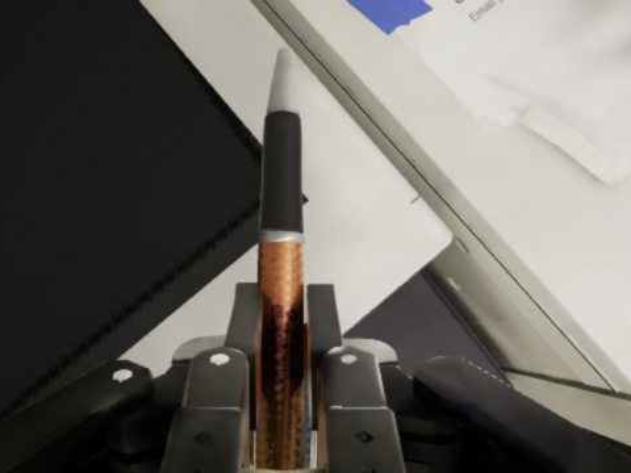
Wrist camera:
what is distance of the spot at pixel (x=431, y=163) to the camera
about 31.4 centimeters

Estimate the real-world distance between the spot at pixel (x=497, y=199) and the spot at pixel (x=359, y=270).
about 7.3 centimeters

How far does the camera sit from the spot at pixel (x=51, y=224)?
about 28.6 centimeters

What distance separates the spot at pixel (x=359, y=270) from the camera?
about 28.8 centimeters

